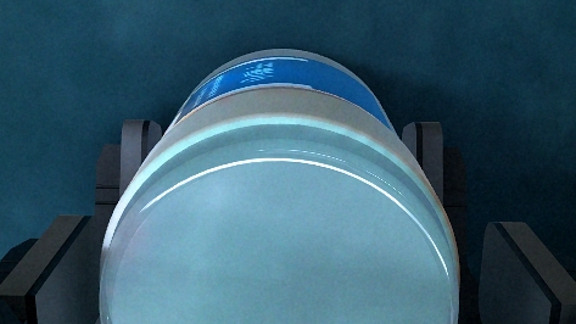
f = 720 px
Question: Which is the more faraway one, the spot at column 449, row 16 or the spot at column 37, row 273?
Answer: The spot at column 449, row 16

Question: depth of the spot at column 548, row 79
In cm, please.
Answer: Roughly 21.2cm

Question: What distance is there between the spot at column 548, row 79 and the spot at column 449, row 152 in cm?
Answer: Roughly 4.9cm

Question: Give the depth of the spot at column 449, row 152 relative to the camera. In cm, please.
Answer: Roughly 18.6cm

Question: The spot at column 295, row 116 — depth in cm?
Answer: Roughly 12.6cm

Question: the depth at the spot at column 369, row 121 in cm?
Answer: Roughly 14.0cm

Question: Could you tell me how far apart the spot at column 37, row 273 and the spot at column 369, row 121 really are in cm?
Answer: Roughly 6.6cm

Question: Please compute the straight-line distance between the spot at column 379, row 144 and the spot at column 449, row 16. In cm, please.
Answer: Roughly 9.3cm

